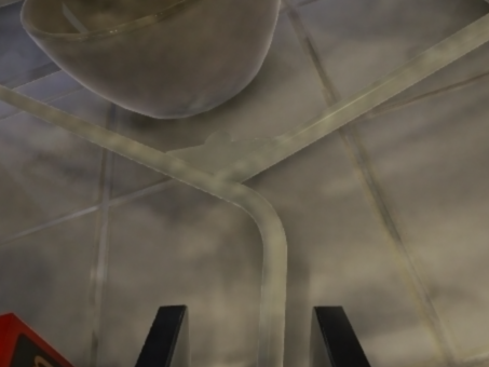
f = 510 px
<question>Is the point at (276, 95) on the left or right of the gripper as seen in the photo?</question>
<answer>right</answer>
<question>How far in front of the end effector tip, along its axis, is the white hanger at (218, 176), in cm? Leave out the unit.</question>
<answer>5.7</answer>
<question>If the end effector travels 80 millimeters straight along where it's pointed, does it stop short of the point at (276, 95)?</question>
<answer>Yes.</answer>
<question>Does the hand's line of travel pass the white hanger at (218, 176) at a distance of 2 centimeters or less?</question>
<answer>No.</answer>
